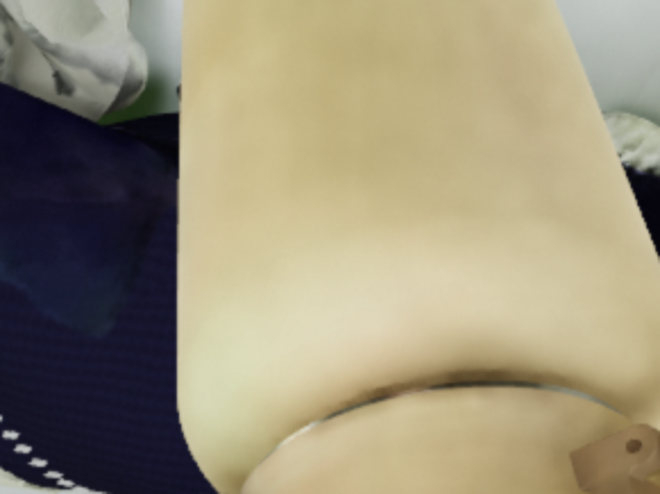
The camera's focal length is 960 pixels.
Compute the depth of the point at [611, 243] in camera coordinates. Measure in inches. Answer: about 5.8 inches
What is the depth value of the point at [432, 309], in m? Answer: about 0.137 metres
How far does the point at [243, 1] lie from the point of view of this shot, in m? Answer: about 0.197 metres
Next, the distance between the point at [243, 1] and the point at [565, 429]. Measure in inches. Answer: about 4.4 inches
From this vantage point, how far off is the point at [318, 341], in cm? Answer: about 14.0 centimetres
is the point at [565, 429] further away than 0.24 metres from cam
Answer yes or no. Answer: no
